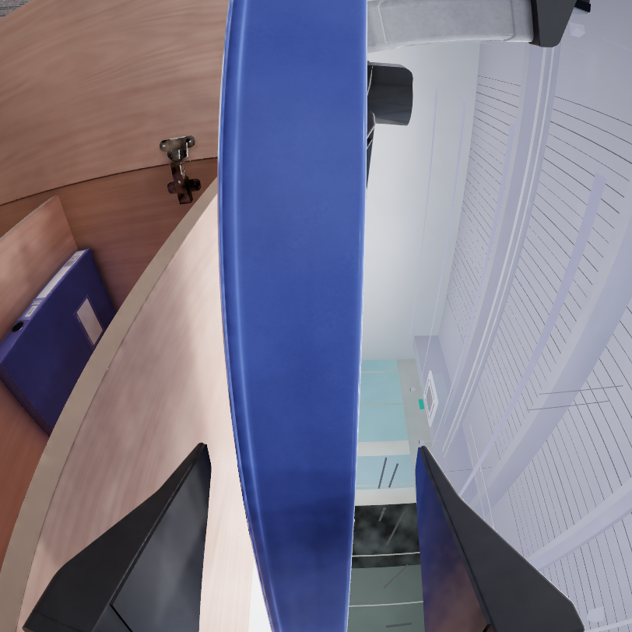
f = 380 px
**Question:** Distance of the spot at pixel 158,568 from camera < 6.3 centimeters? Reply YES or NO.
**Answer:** NO

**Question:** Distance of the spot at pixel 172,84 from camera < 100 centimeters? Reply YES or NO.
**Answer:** YES

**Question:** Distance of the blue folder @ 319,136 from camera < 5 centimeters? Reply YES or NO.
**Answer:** NO

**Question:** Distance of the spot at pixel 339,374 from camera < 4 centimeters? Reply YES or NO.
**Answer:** NO

